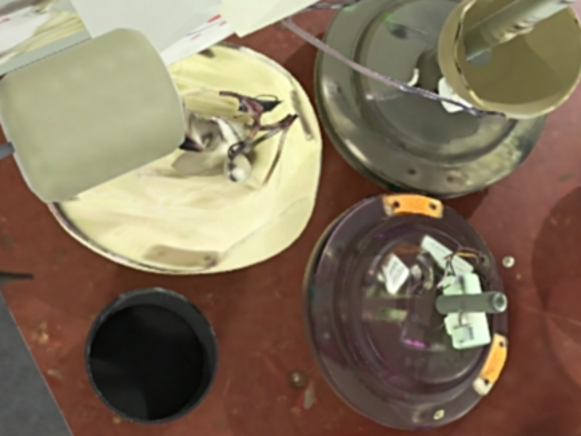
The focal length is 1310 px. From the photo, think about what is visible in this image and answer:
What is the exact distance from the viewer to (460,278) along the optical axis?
3.677ft

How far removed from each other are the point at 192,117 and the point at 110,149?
0.721ft

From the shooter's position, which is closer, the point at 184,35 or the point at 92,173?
the point at 92,173

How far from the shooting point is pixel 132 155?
85.1cm

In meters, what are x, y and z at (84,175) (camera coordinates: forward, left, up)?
(0.842, 0.133, 0.027)

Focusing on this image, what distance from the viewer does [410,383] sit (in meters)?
1.12

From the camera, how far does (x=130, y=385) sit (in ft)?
3.79

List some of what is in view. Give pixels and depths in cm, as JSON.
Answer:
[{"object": "round dark purple dome", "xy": [436, 314], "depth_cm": 113.2}, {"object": "black open container", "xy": [127, 348], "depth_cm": 116.0}, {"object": "cream fan without guard", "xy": [122, 178], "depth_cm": 111.7}]

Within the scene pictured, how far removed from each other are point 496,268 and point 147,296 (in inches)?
12.39

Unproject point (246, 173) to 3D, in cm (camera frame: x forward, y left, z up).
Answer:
(108.8, 3.6, 3.7)

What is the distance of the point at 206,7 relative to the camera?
0.90m

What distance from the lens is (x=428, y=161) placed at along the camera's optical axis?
1168 mm

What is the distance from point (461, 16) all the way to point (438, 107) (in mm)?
157

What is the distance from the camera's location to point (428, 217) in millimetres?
1165

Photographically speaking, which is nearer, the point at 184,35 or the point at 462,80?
the point at 184,35

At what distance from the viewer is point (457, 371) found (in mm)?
1142

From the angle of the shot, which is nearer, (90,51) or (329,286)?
(90,51)

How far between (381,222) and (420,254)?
52 mm
